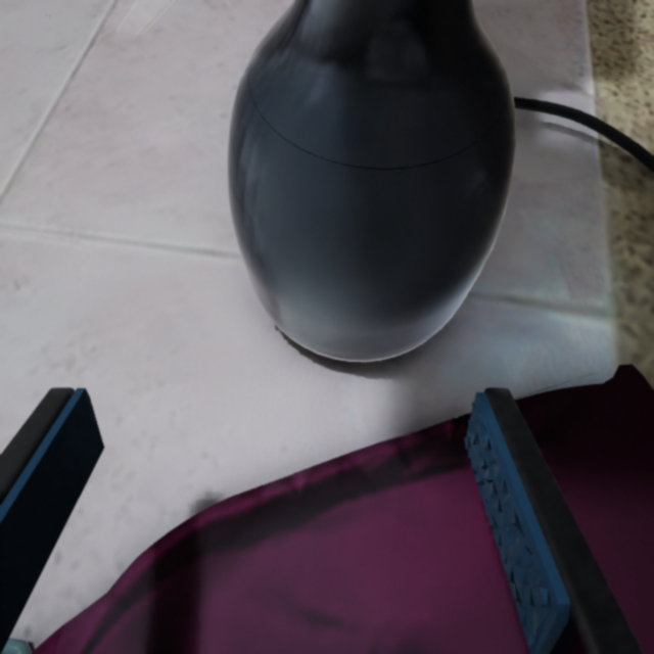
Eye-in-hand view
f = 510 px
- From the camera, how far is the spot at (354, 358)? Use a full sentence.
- From the viewpoint of this photo, the spot at (354, 358) is 8.3 inches away.
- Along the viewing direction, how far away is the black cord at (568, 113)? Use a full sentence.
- From the lens, the black cord at (568, 113) is about 10.9 inches away.
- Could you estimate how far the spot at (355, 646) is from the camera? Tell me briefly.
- The spot at (355, 646) is at a depth of 6.1 inches.
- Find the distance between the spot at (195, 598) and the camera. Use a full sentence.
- Seen from the camera, the spot at (195, 598) lies at a depth of 6.5 inches.
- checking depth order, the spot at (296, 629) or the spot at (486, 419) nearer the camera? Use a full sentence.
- Of the spot at (296, 629) and the spot at (486, 419), the shallower in depth is the spot at (486, 419).
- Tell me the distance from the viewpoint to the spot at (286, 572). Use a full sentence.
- The range from the camera to the spot at (286, 572) is 6.6 inches.
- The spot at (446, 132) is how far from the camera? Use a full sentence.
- In camera coordinates, the spot at (446, 132) has a depth of 6.1 inches.
